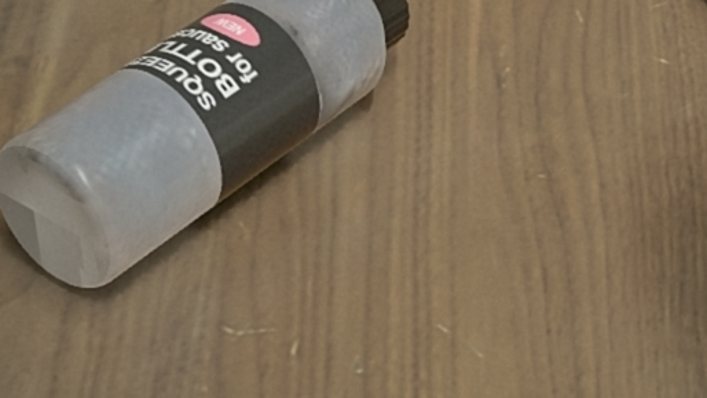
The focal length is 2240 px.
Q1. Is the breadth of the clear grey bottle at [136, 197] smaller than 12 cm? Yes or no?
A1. yes

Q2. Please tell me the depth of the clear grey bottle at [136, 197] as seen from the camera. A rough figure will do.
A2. 79 cm, roughly.

